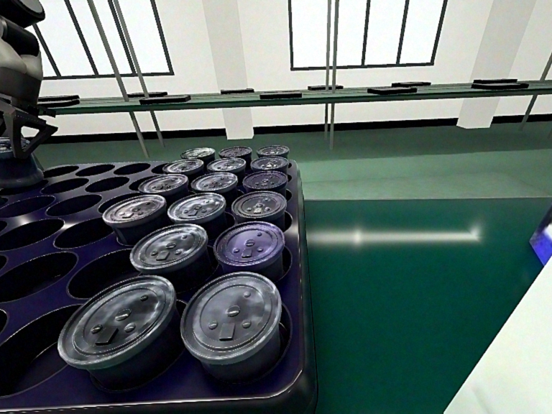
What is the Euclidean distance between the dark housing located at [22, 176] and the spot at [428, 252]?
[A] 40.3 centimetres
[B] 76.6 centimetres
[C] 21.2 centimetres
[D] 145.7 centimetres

B

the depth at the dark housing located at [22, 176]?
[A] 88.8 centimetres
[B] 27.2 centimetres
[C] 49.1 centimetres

C

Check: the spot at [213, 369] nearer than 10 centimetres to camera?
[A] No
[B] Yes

A

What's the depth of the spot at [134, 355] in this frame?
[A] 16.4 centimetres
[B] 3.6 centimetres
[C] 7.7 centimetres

A

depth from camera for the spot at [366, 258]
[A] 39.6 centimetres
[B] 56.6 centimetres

A

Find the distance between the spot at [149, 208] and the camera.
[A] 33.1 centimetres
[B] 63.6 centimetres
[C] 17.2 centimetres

A

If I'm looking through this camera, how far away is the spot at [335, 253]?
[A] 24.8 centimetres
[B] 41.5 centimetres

B

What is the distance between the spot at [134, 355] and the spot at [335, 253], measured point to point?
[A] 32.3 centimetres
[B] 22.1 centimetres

A

